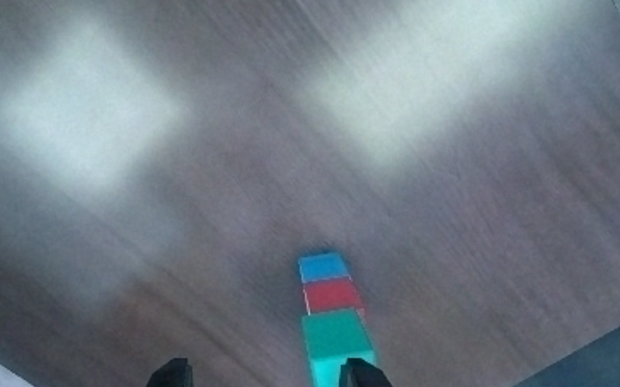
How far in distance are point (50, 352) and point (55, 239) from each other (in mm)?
103

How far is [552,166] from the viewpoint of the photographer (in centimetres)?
24.9

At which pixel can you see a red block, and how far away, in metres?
[331,300], 0.201 metres

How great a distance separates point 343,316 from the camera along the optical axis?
7.38 inches

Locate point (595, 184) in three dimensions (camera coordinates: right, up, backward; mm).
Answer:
(174, 10, -261)

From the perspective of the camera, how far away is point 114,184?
0.195m

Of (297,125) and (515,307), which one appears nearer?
(297,125)

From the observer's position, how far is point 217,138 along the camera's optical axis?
0.645 feet

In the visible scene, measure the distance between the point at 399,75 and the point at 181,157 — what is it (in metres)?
0.140

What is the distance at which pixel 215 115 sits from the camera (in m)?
0.190

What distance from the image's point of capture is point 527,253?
275mm

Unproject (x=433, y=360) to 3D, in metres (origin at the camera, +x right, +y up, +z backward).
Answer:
(0.086, -0.126, -0.304)

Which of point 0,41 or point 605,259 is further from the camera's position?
point 605,259

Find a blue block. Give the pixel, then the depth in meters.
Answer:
(321, 263), 0.235 meters

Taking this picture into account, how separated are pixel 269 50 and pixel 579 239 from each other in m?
0.247

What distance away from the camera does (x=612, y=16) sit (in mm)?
215

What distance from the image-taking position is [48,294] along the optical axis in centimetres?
21.7

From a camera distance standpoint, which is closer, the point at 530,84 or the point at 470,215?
the point at 530,84

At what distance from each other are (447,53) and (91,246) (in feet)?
0.840
